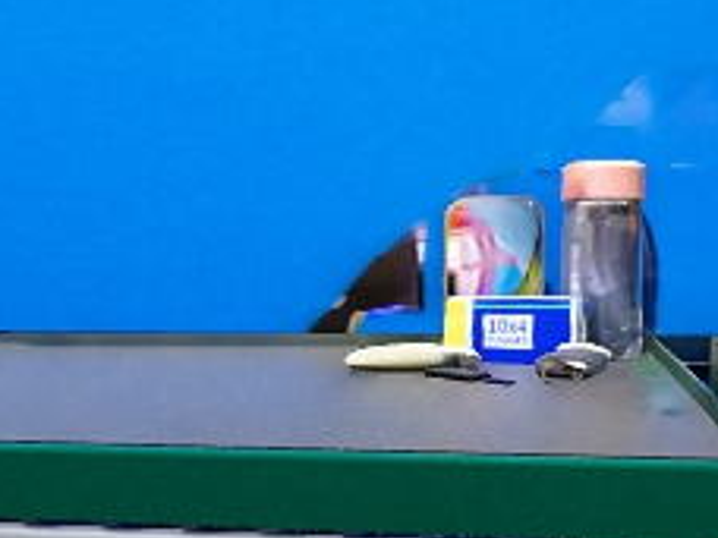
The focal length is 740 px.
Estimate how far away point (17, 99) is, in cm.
68.1
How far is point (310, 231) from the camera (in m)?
0.664
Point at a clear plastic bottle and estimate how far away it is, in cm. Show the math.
Position in the image: (599, 262)
Edges: (561, 281), (642, 281)
Apparent size = 642 − 561 = 81 px
Actual size ≈ 6.3 cm
Distance = focal length × actual size ÷ apparent size = 740 × 6.3 ÷ 81 = 57.6 cm
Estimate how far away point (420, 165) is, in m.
0.646
